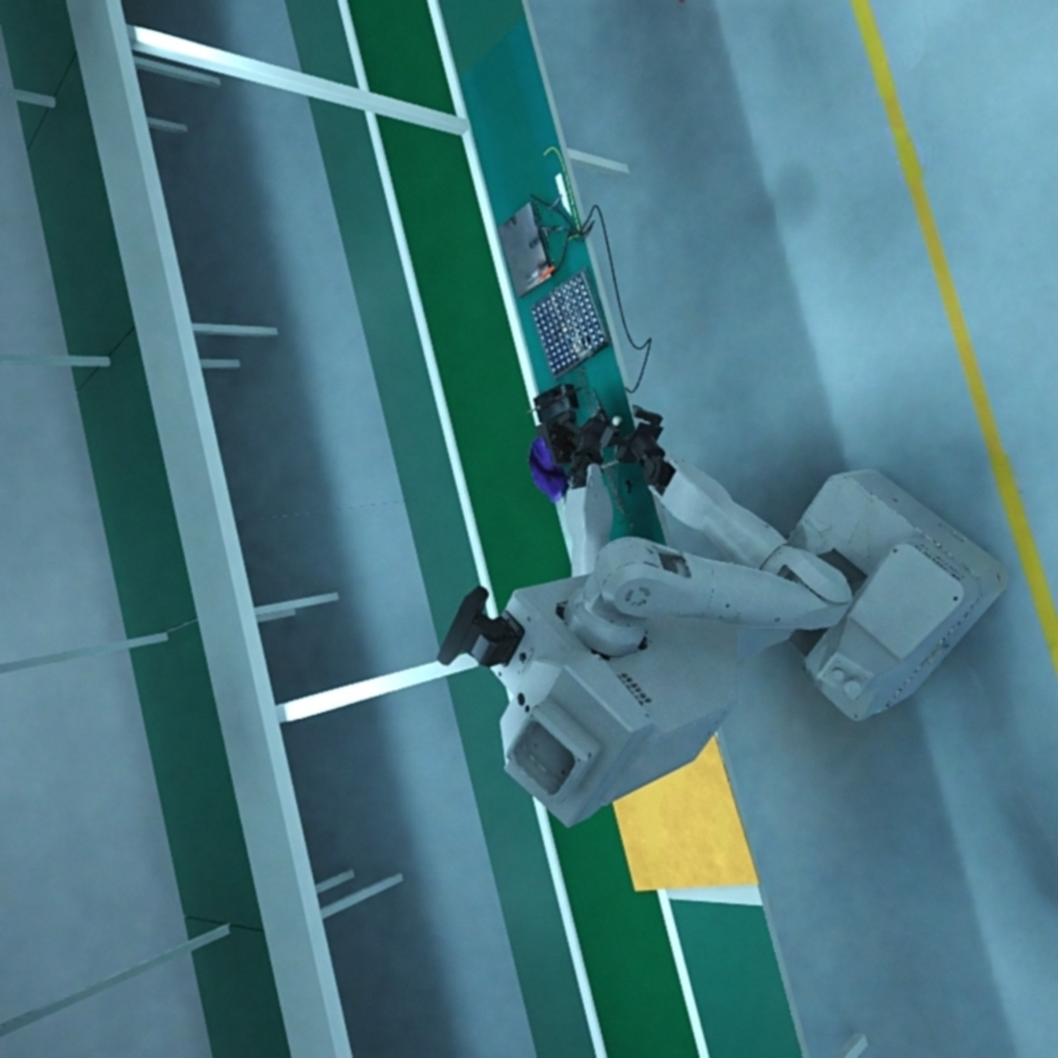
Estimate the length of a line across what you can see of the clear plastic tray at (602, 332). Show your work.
True span ≈ 22.4 cm
Endpoints: (557, 286), (582, 362)
Span in pixels = √((582 − 557)² + (362 − 286)²) = 80 px
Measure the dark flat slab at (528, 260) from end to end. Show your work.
True span ≈ 22.1 cm
Endpoints: (515, 214), (536, 287)
Span in pixels = √((536 − 515)² + (287 − 214)²) = 76 px
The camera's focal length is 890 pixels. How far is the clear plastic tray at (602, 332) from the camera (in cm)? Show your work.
Depth = focal length × true span / span in pixels = 890 × 22.4 / 80 = 249.2 cm
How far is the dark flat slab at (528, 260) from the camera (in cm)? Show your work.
Depth = focal length × true span / span in pixels = 890 × 22.1 / 76 = 258.8 cm
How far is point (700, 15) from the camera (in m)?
2.870
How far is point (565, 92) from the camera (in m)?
3.298
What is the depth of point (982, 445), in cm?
241.1
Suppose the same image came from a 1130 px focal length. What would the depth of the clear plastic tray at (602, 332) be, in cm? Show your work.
Depth = focal length × true span / span in pixels = 1130 × 22.4 / 80 = 316.4 cm
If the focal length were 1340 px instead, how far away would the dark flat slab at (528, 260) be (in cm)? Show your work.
Depth = focal length × true span / span in pixels = 1340 × 22.1 / 76 = 389.7 cm
